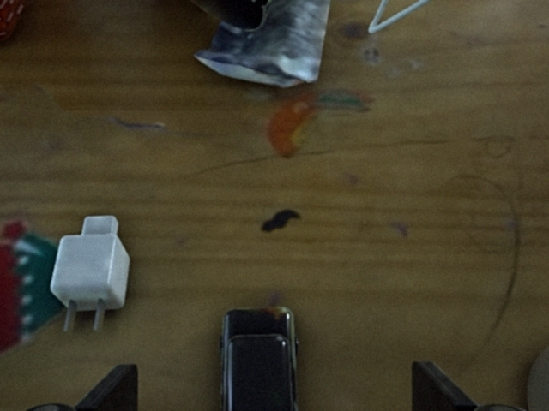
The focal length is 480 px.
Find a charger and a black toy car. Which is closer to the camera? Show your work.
Charger: pixel (82, 257), depth ≈ 21.3 cm
Black toy car: pixel (268, 361), depth ≈ 19.0 cm
Depths: 19.0 < 21.3
Closer: black toy car
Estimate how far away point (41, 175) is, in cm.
27.0
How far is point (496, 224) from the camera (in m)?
0.252
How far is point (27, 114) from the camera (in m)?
0.294
